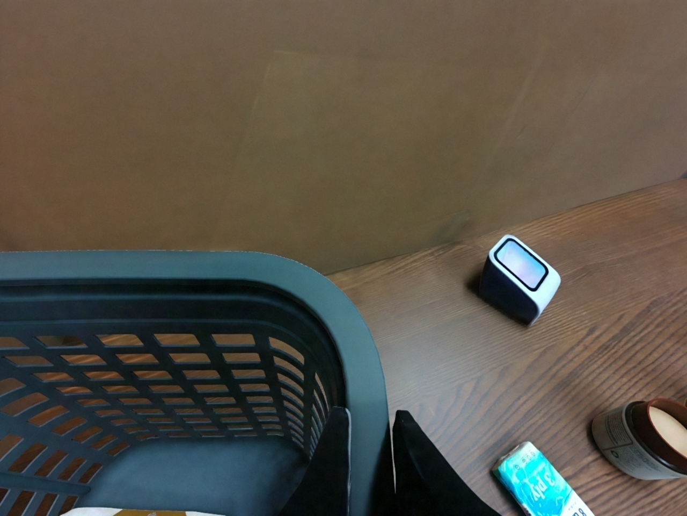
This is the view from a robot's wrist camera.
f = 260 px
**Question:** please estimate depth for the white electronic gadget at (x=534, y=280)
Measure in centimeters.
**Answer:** roughly 42.4 cm

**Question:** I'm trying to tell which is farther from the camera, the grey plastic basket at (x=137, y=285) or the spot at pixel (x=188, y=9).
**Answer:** the spot at pixel (x=188, y=9)

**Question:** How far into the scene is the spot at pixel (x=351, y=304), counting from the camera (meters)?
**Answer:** roughly 0.120 m

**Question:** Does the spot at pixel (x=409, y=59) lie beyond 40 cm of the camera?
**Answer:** no

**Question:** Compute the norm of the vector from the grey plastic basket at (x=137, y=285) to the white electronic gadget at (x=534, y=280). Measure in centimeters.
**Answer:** roughly 50.5 cm

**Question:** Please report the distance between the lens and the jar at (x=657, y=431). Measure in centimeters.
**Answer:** roughly 26.2 cm

